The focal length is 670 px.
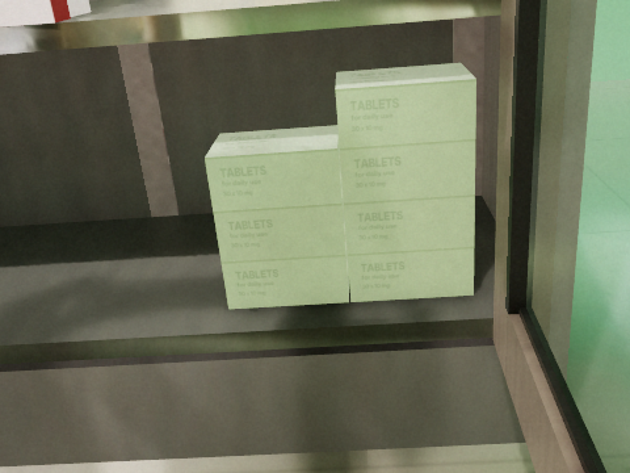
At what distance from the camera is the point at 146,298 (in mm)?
828

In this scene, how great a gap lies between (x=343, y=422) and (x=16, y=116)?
2.257 feet

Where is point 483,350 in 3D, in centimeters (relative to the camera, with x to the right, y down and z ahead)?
(18.3, 12.3, 71.7)

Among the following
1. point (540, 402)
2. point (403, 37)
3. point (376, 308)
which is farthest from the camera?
point (403, 37)

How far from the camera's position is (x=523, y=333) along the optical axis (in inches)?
22.61

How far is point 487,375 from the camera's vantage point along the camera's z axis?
2.394 feet

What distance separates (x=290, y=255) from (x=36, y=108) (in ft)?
1.742

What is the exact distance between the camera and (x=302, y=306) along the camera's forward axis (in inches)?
30.56

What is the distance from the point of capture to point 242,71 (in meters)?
0.991

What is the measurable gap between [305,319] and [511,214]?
0.279m

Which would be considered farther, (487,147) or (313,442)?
(487,147)

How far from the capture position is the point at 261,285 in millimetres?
770

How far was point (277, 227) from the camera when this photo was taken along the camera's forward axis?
0.740m

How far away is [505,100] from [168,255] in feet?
1.791

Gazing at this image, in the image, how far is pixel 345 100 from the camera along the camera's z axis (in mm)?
679

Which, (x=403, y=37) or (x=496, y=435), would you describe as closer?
(x=496, y=435)

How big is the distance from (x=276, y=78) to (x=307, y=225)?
1.127 ft

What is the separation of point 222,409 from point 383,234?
271mm

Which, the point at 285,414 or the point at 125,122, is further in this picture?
the point at 125,122

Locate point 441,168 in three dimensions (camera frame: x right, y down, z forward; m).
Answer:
(0.135, -0.072, 0.704)

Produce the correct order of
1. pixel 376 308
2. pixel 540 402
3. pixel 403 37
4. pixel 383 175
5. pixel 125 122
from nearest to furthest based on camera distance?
pixel 540 402 < pixel 383 175 < pixel 376 308 < pixel 403 37 < pixel 125 122

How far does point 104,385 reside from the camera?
0.755 meters

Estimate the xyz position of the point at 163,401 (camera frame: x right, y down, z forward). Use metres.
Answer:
(-0.172, 0.188, 0.761)
